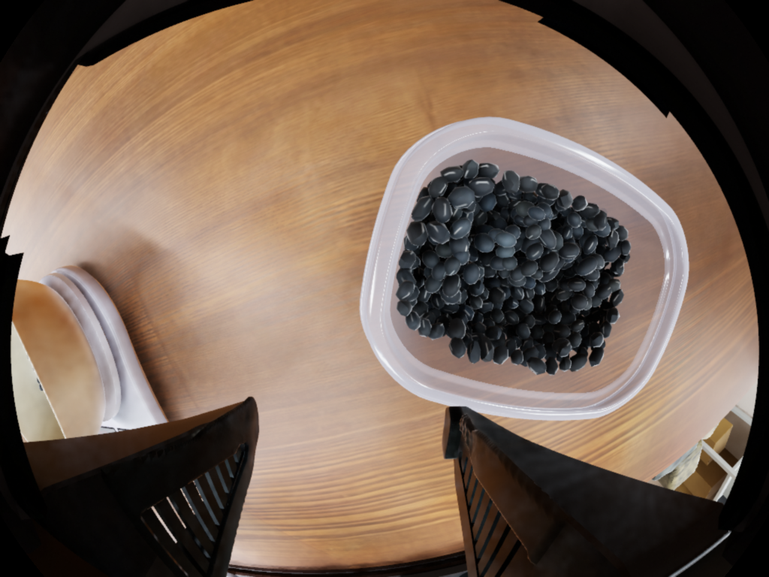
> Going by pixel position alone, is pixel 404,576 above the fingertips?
no
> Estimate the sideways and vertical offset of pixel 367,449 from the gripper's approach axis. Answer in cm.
0.2 to the left / 11.1 down
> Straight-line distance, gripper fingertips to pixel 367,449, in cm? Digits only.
15.2
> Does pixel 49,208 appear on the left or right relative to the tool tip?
left
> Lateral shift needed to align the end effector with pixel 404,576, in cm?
3.4 to the right
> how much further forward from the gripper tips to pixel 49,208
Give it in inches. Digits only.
4.1
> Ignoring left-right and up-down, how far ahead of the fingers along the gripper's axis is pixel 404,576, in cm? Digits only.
8.1
